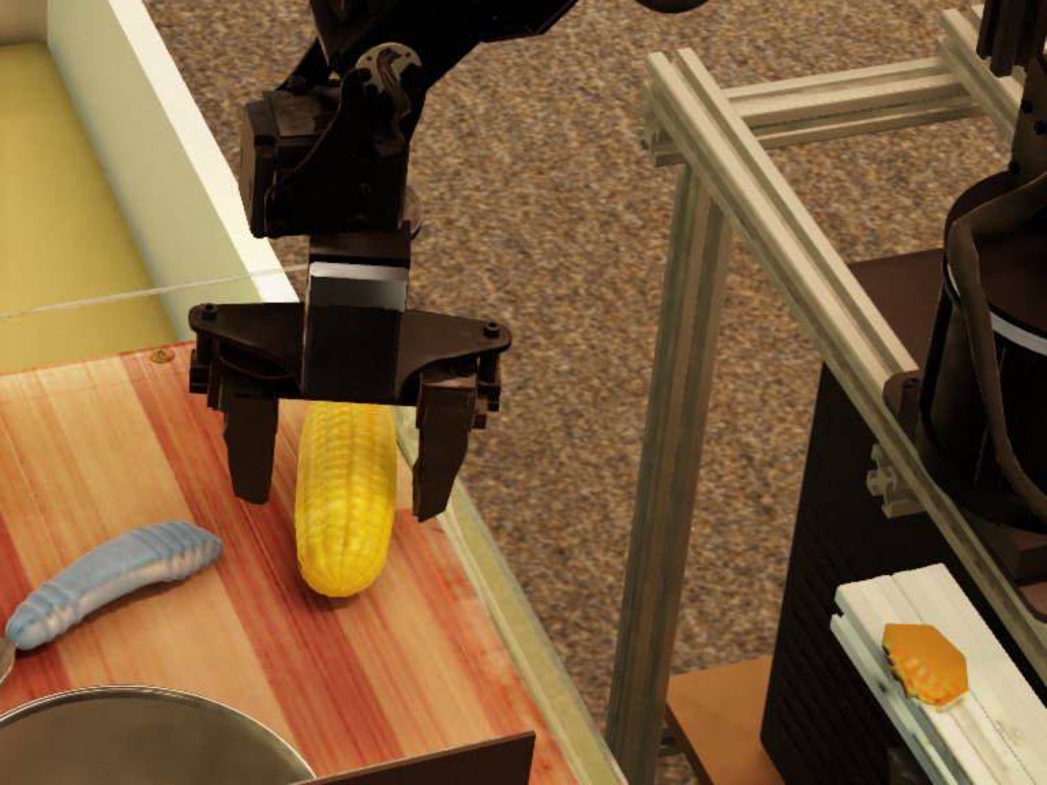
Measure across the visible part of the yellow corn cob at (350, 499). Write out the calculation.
Physical span ~ 3.2 cm
Edge pixels: (295, 497), (395, 502)
Span in pixels = sqrt((395 - 295)**2 + (502 - 497)**2) = 100 px
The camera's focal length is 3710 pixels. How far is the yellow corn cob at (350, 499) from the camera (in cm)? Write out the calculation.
Distance from the camera = focal length * physical span / span in pixels = 3710 * 3.2 / 100 = 118.7 cm
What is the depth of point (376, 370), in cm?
111.1
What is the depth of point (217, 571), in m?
1.182
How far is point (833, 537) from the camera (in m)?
1.528
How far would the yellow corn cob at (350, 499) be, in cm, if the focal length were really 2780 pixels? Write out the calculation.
Distance from the camera = focal length * physical span / span in pixels = 2780 * 3.2 / 100 = 89.0 cm
